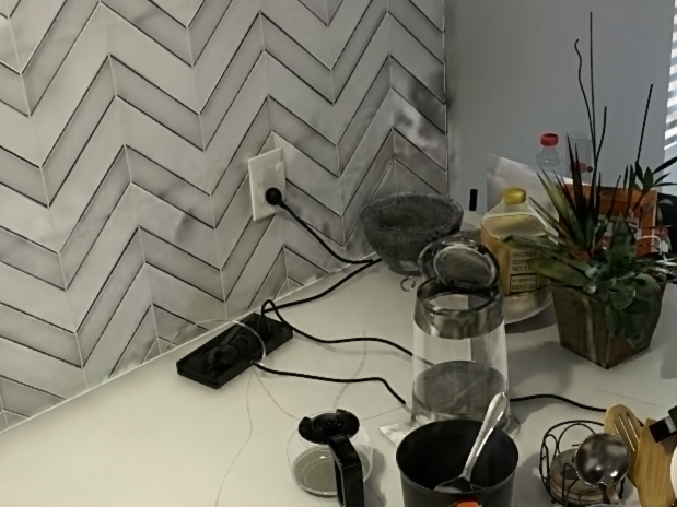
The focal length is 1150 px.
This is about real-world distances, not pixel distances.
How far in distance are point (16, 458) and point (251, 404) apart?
0.379 m

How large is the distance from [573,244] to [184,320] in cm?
70.6

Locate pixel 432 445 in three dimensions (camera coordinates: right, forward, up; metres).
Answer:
(0.136, 1.649, -0.277)

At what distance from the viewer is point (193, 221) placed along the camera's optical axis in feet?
6.673

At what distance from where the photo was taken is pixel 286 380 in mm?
1972

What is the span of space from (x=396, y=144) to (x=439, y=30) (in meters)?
0.242

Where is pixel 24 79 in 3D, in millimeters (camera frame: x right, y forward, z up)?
(-465, 1741, 258)

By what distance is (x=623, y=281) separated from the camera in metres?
1.847

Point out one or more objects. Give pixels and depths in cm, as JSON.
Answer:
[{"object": "stone mortar", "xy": [397, 216], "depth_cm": 233.3}, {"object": "glass coffee carafe", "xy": [339, 470], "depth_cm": 162.9}, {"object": "small steel ladle", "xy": [591, 467], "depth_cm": 135.0}, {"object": "green potted plant", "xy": [608, 310], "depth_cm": 181.7}]

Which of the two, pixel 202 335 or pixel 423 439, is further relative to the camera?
pixel 202 335

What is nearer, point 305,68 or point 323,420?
point 323,420

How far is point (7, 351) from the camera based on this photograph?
6.091 feet

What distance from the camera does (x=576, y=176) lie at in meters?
1.891

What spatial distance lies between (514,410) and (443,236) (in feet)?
1.493

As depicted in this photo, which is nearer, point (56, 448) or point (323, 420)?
point (323, 420)

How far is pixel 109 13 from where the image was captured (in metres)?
1.805

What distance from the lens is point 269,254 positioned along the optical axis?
7.155 ft

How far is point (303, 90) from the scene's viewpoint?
2.117 m
